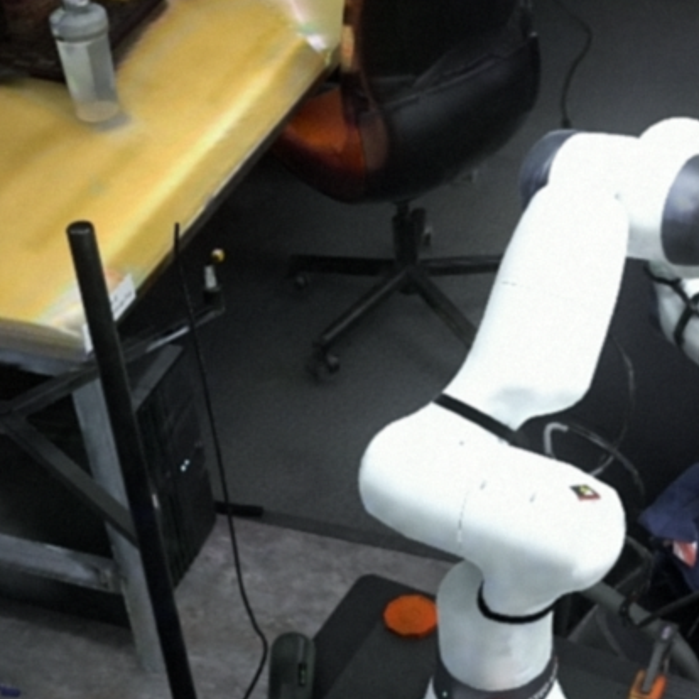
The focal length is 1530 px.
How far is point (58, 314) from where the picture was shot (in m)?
2.346

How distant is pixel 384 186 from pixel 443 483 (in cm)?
174.6

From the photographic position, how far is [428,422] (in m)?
1.379

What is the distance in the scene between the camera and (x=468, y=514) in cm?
134.1

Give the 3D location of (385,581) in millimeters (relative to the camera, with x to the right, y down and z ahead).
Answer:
(44, 282, 1856)

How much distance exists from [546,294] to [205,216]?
1338 mm

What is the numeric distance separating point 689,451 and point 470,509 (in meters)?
0.984

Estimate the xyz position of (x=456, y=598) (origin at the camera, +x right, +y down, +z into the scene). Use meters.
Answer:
(0.101, 0.234, 1.436)

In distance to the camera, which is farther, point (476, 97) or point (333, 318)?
point (333, 318)

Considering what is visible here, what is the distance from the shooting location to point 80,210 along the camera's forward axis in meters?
2.590

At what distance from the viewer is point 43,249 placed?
2.501m

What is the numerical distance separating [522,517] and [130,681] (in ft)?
5.229

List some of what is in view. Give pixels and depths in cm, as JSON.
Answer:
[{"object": "dark rounded cylinder", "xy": [286, 698], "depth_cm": 166.5}, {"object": "orange round cap", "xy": [424, 620], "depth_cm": 177.2}, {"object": "shaker", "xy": [76, 54], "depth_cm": 275.1}, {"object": "office chair", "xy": [428, 36], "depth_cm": 291.5}]

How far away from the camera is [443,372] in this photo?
339.2 centimetres

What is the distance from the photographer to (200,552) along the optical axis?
299.7cm

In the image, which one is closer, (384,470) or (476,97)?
(384,470)

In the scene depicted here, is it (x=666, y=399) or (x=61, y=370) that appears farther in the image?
(x=61, y=370)

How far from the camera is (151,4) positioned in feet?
10.527
